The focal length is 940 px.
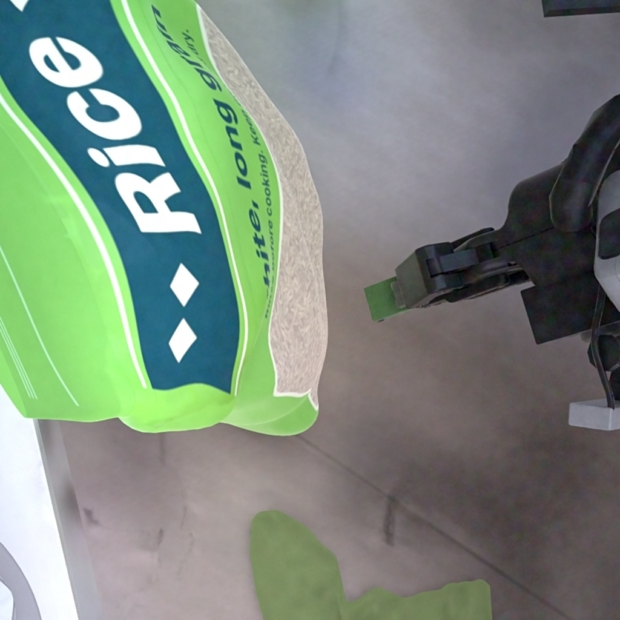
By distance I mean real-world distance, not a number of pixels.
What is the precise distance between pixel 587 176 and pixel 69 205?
0.242 metres

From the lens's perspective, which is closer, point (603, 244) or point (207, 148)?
point (603, 244)

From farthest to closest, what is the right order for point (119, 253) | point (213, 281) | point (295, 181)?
point (295, 181) → point (213, 281) → point (119, 253)

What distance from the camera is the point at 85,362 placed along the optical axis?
38.8 centimetres

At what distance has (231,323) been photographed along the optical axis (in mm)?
451

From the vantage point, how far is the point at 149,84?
0.468m

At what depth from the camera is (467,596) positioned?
2.387ft

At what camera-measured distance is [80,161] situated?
0.429m

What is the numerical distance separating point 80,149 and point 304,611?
0.423m

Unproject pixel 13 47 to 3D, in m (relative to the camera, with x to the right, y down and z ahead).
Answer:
(-0.140, -0.123, 0.440)

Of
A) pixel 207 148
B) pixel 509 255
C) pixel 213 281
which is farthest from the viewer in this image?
pixel 509 255

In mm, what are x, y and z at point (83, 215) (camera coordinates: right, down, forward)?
(-101, -42, 417)

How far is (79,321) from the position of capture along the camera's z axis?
396 mm

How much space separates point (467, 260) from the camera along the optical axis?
525 millimetres

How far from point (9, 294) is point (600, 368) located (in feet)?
0.952

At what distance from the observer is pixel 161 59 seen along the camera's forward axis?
0.485 m

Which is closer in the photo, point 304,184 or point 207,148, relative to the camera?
point 207,148

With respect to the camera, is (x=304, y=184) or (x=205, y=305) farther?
(x=304, y=184)

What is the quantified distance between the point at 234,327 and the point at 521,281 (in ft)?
0.649

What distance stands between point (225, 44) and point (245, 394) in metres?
0.208

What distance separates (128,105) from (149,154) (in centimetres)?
2.7

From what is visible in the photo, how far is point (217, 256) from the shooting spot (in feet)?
1.490

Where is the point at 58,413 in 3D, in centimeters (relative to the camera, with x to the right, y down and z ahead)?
(-9.2, 3.8, 34.2)
